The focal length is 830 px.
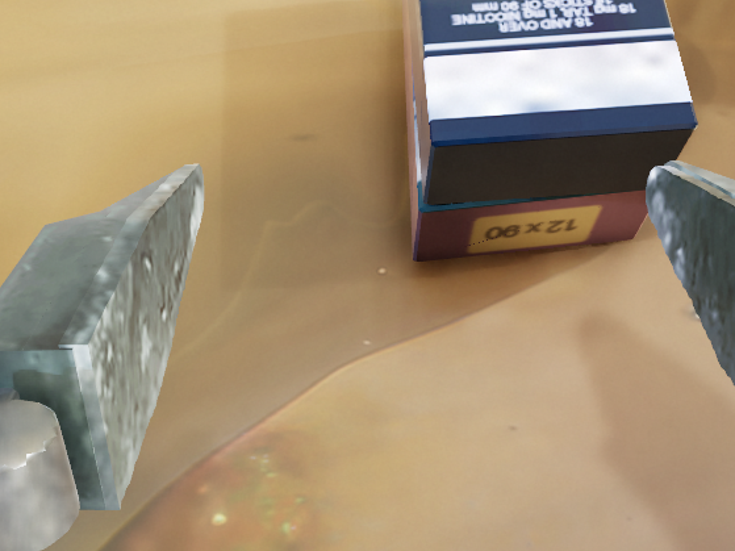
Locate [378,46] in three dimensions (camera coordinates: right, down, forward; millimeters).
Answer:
(3, -69, 251)

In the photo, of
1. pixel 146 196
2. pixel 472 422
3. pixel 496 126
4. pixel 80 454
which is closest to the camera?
pixel 80 454

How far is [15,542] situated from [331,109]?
18.5 cm

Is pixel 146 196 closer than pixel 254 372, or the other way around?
pixel 146 196

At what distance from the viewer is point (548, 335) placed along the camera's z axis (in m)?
0.206

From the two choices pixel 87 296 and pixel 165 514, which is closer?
pixel 87 296

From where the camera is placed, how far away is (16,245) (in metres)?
0.217

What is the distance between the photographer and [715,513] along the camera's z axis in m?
0.186

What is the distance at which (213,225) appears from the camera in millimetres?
220

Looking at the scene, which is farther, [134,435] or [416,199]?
[416,199]

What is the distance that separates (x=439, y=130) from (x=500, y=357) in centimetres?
6.0

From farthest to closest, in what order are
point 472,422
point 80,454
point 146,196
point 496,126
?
point 472,422
point 496,126
point 146,196
point 80,454

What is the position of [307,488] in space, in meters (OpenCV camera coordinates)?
(-0.014, 0.048, 0.187)

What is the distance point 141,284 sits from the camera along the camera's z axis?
9.2cm

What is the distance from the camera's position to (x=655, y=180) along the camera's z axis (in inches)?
5.05

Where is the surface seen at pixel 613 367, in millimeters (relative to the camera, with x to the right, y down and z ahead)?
(59, 22, 202)

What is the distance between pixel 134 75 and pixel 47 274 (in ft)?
0.573

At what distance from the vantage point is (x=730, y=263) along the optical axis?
0.103 metres

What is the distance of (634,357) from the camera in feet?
0.667

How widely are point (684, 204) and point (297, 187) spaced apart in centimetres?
12.7

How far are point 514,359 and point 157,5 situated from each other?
0.514ft

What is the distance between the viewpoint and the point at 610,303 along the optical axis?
0.210m

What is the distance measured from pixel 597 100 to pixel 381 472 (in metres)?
0.094
